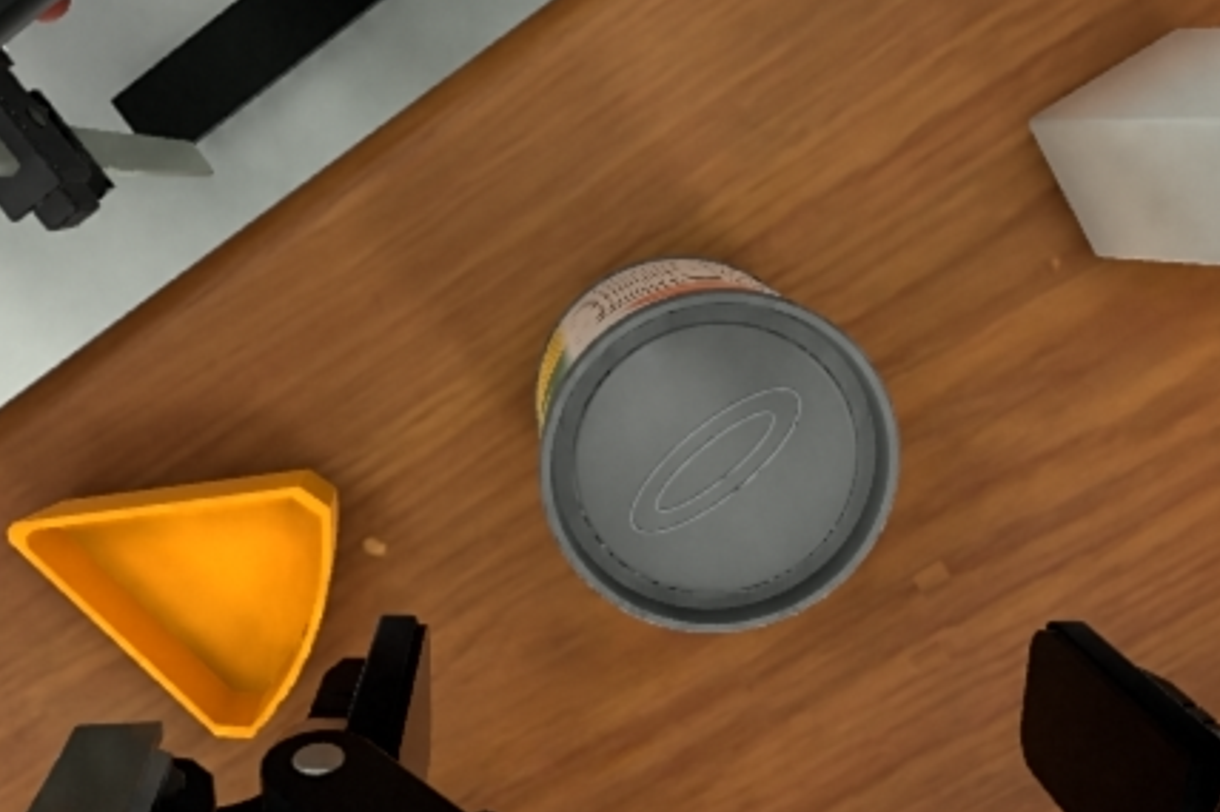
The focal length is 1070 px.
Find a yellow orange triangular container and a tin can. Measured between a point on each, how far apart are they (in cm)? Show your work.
Yellow orange triangular container: pixel (232, 639), depth: about 26.0 cm
Tin can: pixel (605, 289), depth: about 22.8 cm
Offset across the image: about 11.9 cm
Depth offset = 26.0 - 22.8 = 3.2 cm
Total distance = sqrt(offset across the image^2 + depth offset^2) = sqrt(11.9^2 + 3.2^2) = 12.3 cm
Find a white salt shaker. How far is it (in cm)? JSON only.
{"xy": [1153, 152], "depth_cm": 19.4}
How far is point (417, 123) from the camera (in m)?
0.24
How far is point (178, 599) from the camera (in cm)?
25.8
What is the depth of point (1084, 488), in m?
0.25
